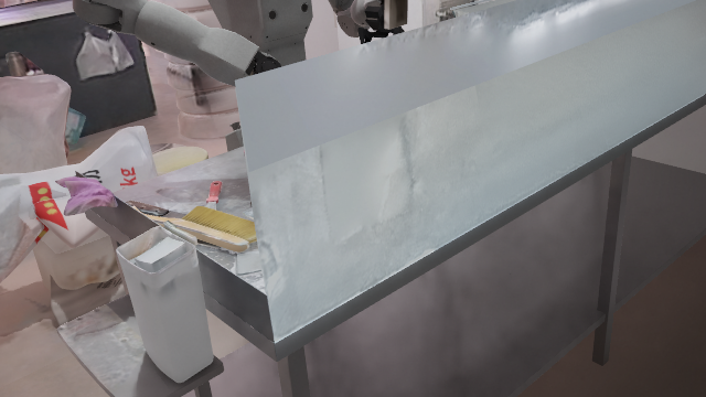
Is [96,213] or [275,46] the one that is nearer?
[96,213]

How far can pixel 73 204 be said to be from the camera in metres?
1.38

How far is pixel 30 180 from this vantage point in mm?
2465

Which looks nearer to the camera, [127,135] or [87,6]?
[87,6]

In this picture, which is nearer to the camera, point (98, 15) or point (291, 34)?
point (98, 15)

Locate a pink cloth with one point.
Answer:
(96, 194)

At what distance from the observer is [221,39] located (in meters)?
1.55

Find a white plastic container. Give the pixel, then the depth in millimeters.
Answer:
(179, 338), 1183 millimeters

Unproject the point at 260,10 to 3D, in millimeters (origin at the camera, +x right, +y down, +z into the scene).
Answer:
(-268, -548, 1943)

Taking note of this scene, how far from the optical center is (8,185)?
2415 millimetres

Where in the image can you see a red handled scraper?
(213, 190)

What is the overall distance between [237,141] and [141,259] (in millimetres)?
1276

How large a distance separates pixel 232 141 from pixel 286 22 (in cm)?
60.8

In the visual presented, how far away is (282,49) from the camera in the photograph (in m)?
2.09

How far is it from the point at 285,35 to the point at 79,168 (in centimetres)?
106.1

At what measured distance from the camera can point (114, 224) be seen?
1.50 m

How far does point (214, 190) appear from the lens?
1.62 metres

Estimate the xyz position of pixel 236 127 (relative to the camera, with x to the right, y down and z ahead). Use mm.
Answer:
(-432, -264, 2478)

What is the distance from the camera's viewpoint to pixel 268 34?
199.3 centimetres

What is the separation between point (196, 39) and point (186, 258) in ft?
2.02
